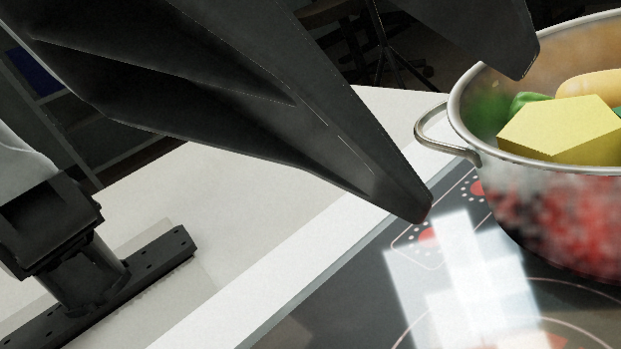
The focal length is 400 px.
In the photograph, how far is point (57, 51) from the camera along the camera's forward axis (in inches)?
3.40

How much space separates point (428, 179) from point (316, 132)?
0.487ft

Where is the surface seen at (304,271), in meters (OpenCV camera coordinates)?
(-0.001, 0.044, 0.194)

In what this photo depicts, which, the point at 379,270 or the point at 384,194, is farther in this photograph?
the point at 379,270

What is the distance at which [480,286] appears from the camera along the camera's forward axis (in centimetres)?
13.7

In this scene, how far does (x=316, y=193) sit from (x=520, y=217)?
0.39 metres

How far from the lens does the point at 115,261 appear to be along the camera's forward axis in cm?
48.5

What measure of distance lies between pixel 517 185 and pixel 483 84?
0.07 metres

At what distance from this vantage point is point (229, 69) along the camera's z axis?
7.3 centimetres

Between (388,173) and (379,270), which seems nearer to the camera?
(388,173)

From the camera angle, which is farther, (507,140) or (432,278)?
(432,278)

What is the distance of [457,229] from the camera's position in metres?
0.16

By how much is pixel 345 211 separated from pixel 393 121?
1.299 ft

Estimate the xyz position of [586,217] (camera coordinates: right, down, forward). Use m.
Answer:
(0.074, 0.012, 0.097)

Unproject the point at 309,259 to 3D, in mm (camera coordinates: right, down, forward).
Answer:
(2, 40, 199)

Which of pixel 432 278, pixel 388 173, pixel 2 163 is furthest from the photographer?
pixel 2 163

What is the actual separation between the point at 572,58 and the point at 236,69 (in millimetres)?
169

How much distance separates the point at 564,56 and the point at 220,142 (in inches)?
6.46

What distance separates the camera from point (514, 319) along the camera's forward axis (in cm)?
12.1

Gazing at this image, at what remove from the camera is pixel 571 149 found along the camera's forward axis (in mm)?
111

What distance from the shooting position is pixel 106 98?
0.323 ft

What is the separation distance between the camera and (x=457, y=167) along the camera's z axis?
0.20 m

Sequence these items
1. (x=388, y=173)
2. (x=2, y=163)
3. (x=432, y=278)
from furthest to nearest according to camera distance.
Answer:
(x=2, y=163) > (x=432, y=278) > (x=388, y=173)
